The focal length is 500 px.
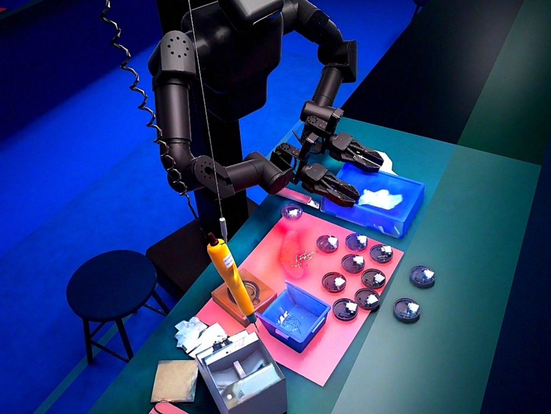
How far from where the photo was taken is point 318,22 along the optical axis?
1473mm

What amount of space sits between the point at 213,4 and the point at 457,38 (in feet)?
4.87

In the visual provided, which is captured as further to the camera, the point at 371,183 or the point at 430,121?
the point at 430,121

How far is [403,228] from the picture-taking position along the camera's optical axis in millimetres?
1418

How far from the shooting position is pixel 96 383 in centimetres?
201.6

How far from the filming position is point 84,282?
1.82 metres

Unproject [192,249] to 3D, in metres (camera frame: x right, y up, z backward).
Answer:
(-0.361, -0.186, -2.177)

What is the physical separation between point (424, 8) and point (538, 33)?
588 mm

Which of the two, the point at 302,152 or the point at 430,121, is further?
the point at 430,121

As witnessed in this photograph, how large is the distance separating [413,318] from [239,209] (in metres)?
0.93

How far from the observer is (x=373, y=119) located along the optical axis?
1902 mm

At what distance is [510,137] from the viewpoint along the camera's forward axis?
5.848 feet

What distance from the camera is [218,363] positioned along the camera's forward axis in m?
1.03

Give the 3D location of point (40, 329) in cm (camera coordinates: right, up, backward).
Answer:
(-104.3, -54.2, -221.8)

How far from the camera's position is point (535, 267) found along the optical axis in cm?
134.5

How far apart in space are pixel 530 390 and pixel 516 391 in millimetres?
32

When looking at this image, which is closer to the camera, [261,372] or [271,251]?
[261,372]
